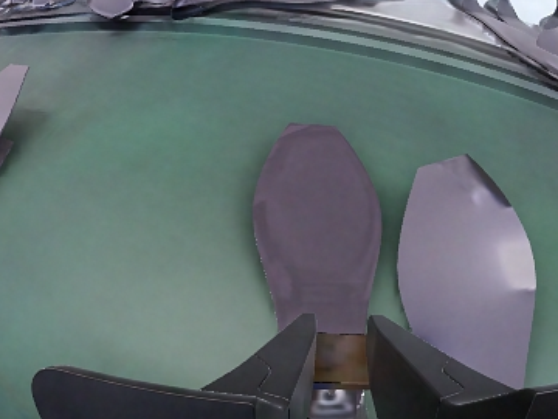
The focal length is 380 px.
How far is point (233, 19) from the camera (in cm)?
41.3
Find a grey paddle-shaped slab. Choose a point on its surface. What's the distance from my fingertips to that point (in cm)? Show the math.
Where the fingertips would meet: at (336, 331), depth ≈ 10.8 cm
Grey paddle-shaped slab: at (296, 218), depth ≈ 22.7 cm
Ahead = object depth - fingertip depth = 22.7 - 10.8 = 11.9 cm
Right of the fingertips ≈ -1.7 cm
Down from the fingertips ≈ -3.1 cm
Straight-line distance = sqrt(ahead^2 + right^2 + down^2) = sqrt(11.9^2 + (-1.7)^2 + (-3.1)^2) = 12.4 cm
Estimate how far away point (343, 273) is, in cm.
21.0
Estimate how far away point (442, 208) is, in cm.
22.0
